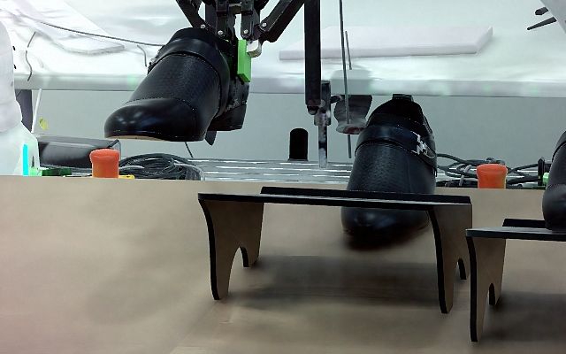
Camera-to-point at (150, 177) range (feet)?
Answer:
9.3
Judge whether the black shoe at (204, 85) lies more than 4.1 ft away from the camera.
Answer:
Yep
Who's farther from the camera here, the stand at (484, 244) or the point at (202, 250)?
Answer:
point at (202, 250)
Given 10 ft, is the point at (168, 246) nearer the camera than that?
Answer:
Yep
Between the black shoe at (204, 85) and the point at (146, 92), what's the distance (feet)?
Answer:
0.2
